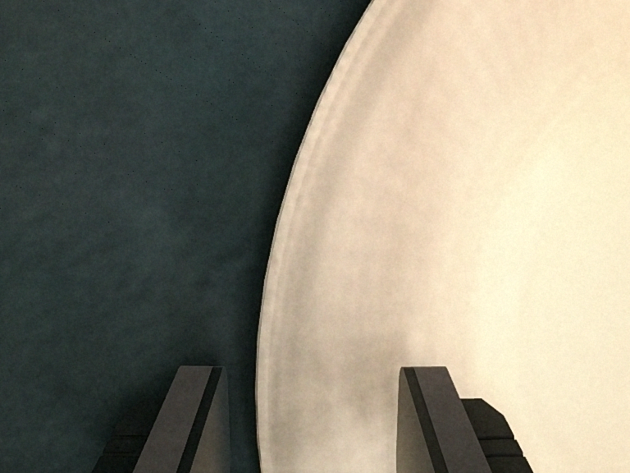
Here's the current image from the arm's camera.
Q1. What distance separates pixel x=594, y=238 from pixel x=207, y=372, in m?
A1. about 0.092m

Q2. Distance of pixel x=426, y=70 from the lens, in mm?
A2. about 115mm

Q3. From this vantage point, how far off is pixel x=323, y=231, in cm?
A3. about 11.2cm

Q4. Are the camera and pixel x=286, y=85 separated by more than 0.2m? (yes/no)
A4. no

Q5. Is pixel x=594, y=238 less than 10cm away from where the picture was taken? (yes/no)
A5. no

